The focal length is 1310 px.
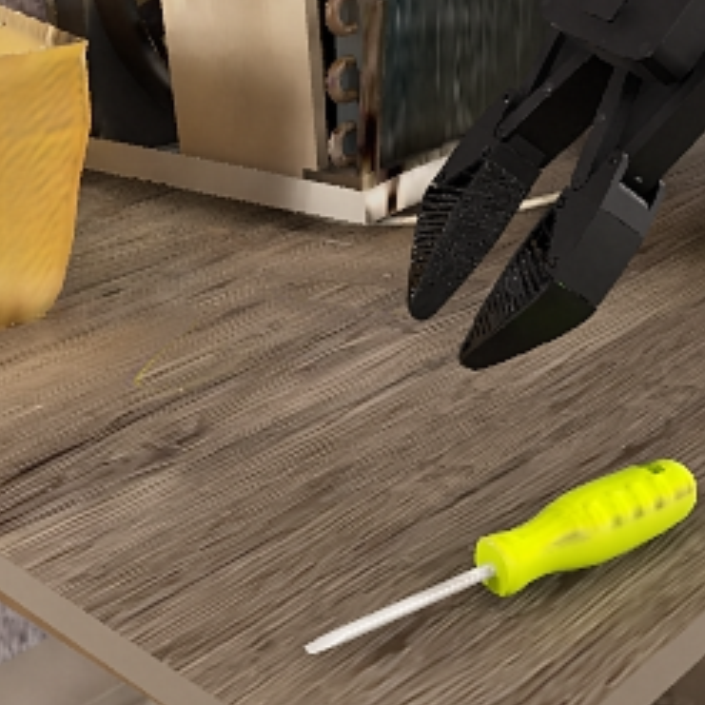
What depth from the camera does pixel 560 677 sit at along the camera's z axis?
0.421m

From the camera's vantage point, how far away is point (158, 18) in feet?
3.370

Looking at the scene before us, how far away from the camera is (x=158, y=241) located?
852 mm

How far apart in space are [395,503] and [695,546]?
0.119 metres

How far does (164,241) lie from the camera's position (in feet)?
2.793

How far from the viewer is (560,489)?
20.94 inches

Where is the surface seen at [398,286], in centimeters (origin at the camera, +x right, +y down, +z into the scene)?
(2.6, -3.7, 75.1)

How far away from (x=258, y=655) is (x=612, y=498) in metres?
0.139

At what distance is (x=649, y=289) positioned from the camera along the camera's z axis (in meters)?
0.724

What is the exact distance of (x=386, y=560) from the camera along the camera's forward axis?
491 mm

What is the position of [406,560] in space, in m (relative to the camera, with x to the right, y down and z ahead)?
(0.021, 0.079, 0.490)

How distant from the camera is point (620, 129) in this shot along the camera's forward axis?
492 mm

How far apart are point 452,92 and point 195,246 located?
197 millimetres

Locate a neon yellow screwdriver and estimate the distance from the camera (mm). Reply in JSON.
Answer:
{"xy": [663, 489], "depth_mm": 480}
